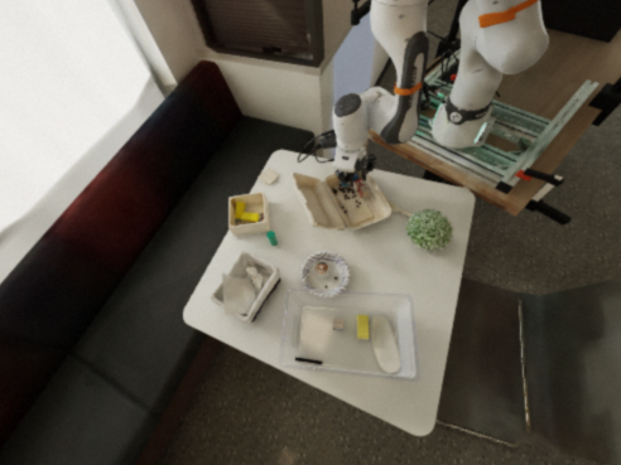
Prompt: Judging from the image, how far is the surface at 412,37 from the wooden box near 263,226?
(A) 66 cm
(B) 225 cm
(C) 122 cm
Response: (A)

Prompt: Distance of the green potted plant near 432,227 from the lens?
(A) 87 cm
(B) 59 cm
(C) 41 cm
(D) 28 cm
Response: (A)

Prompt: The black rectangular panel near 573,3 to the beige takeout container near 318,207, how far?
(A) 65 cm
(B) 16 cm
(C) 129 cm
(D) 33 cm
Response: (C)

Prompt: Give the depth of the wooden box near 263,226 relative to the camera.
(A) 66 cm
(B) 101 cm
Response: (B)

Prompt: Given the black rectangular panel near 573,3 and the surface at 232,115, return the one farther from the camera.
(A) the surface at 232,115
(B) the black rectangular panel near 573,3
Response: (A)

